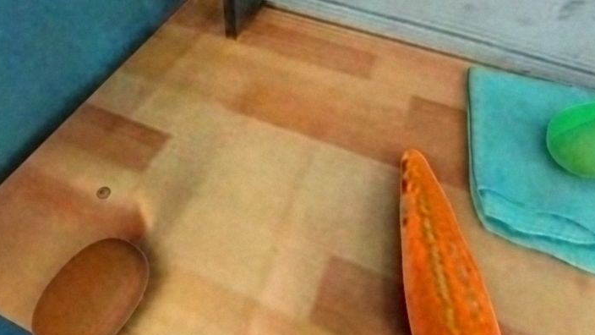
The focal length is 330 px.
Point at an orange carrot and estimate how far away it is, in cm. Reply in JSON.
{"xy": [451, 320], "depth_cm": 11.6}
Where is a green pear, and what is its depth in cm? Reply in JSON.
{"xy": [592, 144], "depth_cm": 15.9}
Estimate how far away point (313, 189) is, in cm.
17.6
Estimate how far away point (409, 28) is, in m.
0.246
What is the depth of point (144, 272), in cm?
13.6
